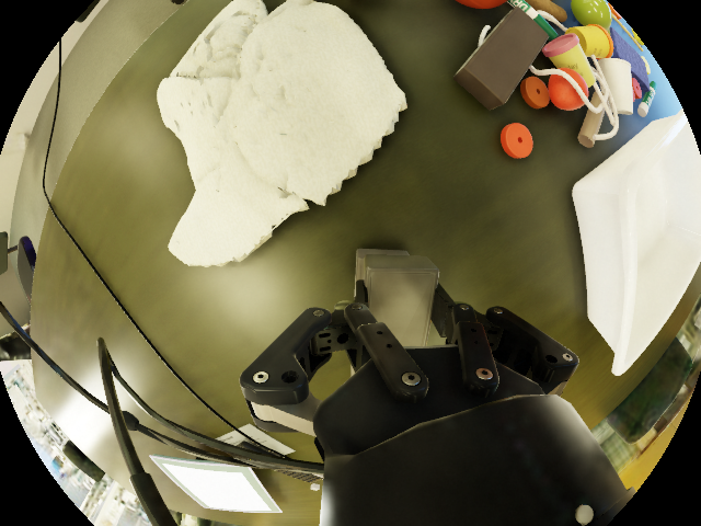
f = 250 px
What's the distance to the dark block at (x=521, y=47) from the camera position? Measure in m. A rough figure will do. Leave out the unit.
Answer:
0.13
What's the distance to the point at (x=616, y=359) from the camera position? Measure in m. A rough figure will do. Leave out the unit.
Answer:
0.16
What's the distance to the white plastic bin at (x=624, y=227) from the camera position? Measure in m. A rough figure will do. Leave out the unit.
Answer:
0.11
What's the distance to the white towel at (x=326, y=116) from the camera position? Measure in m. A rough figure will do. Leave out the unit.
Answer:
0.16
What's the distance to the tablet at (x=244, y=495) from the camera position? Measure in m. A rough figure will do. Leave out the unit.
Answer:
0.34
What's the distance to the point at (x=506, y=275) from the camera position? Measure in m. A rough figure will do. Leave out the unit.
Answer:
0.23
